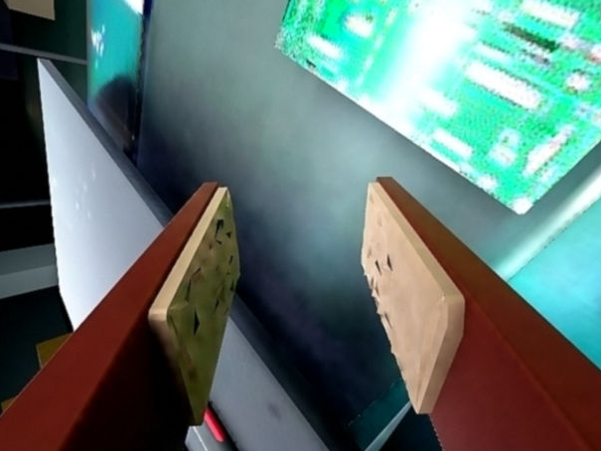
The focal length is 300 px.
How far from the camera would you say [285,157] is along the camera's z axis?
22.0cm

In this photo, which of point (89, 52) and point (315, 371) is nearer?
point (315, 371)

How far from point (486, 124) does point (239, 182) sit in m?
0.197

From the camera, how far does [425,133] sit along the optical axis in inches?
4.73

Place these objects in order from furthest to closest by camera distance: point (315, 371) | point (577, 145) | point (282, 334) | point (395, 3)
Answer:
point (282, 334)
point (315, 371)
point (395, 3)
point (577, 145)

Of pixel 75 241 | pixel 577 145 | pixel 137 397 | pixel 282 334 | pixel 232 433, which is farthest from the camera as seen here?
pixel 75 241

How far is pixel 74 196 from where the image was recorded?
306 millimetres

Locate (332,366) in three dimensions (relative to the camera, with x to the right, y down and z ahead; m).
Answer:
(0.023, 0.103, 0.221)

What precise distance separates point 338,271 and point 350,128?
3.62 inches

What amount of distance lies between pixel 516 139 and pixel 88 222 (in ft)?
1.063

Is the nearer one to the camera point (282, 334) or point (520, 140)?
point (520, 140)

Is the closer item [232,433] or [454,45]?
[454,45]

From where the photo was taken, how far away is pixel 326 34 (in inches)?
5.68

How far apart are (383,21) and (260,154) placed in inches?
5.29

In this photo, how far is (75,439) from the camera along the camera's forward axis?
0.022 meters

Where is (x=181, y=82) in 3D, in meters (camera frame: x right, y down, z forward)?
(-0.120, -0.144, 0.304)

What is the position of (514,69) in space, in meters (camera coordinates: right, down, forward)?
(0.070, -0.051, 0.098)

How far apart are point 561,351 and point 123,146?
49.5 cm

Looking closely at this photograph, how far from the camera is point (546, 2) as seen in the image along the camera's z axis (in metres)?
0.090

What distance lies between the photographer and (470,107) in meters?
0.108

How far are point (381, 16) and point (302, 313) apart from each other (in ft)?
0.632

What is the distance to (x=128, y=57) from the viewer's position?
1.187 feet

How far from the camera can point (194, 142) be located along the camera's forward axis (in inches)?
12.04
